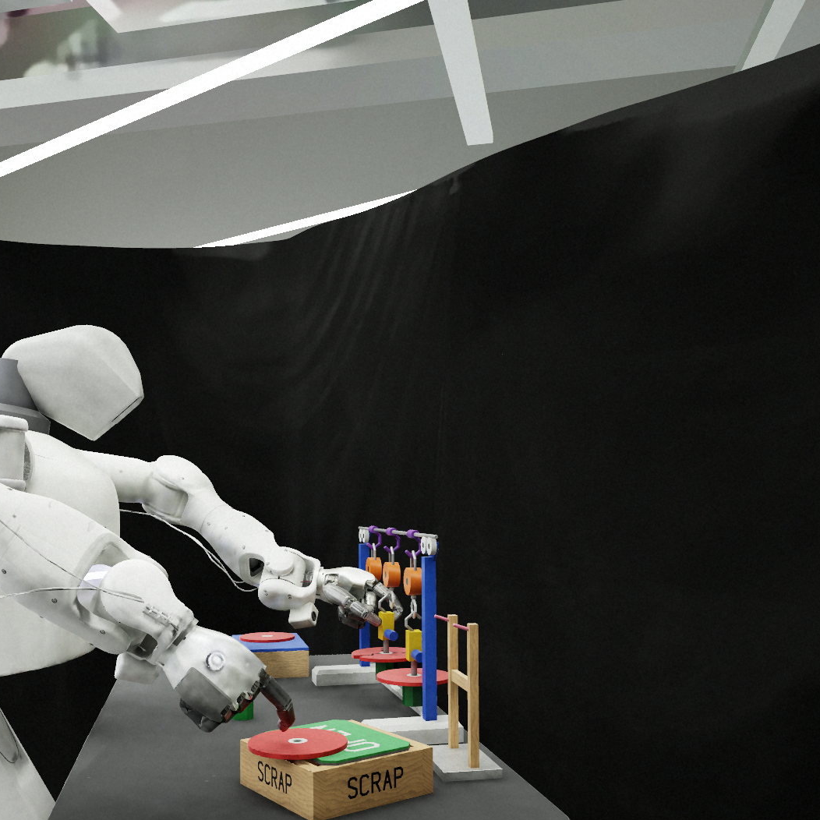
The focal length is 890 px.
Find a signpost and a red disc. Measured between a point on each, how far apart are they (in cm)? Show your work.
Signpost: pixel (471, 758), depth ≈ 118.2 cm
Red disc: pixel (295, 742), depth ≈ 110.2 cm
Gap across the image ≈ 23.1 cm
Depth gap = 118.2 − 110.2 = 8.0 cm
Total distance = √(gap across the image² + depth gap²) = √(23.1² + 8.0²) = 24.4 cm
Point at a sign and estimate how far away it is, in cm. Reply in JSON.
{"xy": [369, 747], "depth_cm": 109.7}
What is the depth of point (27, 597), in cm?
95.2
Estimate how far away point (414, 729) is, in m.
1.339
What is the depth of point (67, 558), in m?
0.953
